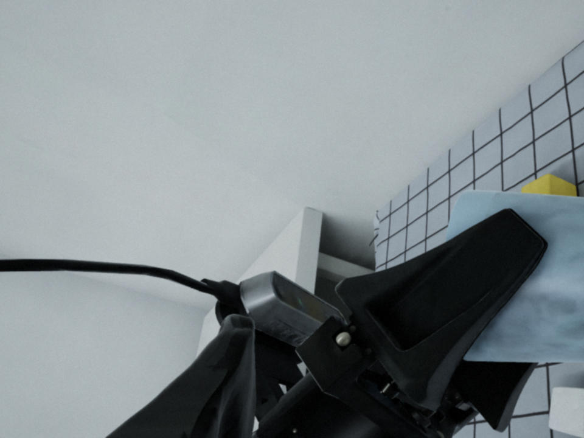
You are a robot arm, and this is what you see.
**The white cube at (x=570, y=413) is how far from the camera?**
roughly 42.5 cm

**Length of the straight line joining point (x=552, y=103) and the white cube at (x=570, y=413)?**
roughly 32.0 cm

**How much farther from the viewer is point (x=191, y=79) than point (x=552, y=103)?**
roughly 11.6 cm

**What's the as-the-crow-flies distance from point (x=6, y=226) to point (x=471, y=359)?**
roughly 110.6 cm

